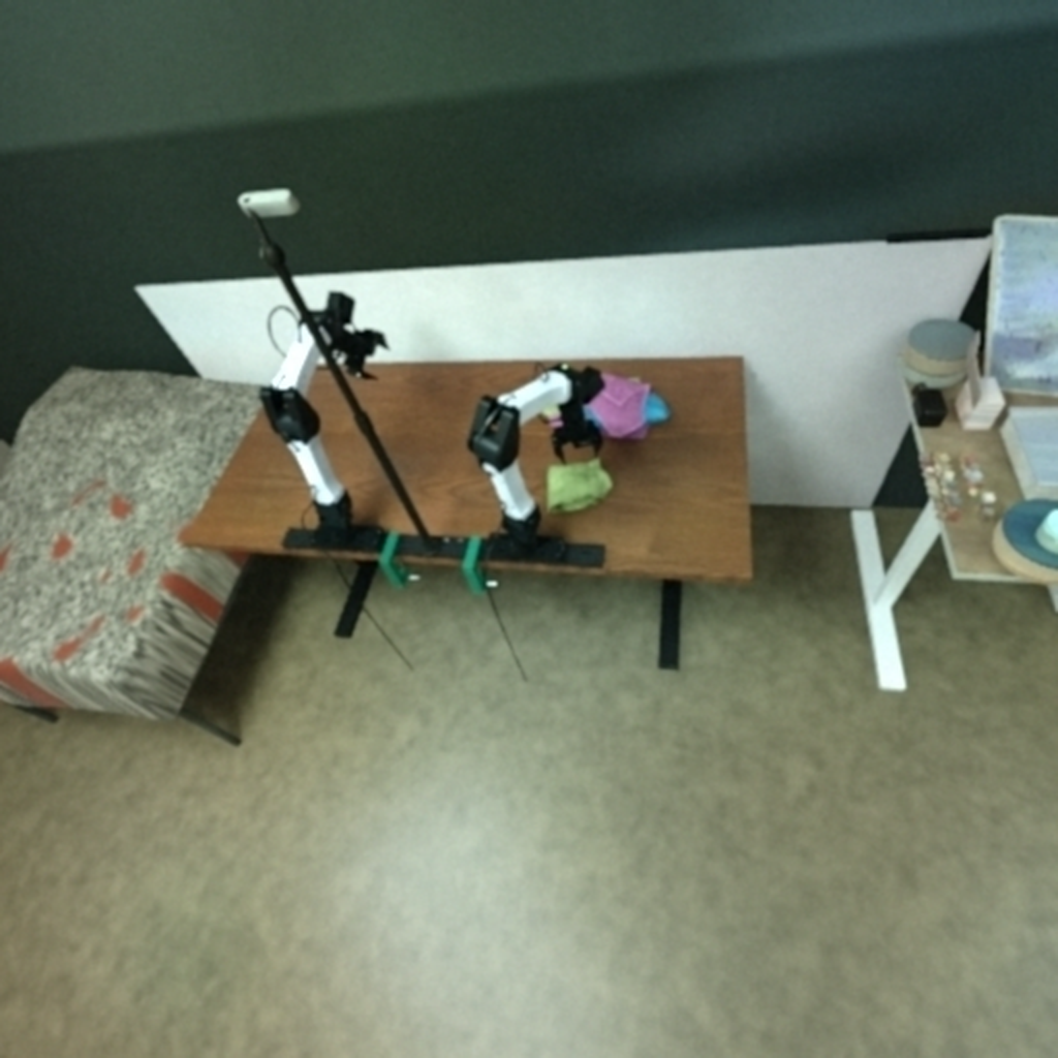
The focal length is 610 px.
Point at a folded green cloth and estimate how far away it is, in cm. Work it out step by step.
Pixel: (569, 486)
Edge pixels: (547, 490), (609, 479)
Size in pixels = sqrt((609 - 547)**2 + (490 - 479)**2) = 63 px
True size ~ 17.0 cm
Distance from the camera = focal length * true size / size in pixels = 610 * 17.0 / 63 = 164.6 cm
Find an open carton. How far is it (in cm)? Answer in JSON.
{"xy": [978, 401], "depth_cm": 151.4}
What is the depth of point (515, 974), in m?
1.677
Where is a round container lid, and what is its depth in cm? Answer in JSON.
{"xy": [943, 337], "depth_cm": 163.5}
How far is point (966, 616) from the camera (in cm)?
204.8
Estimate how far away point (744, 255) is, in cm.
162.9
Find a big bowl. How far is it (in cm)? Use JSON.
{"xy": [1023, 569], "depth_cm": 129.9}
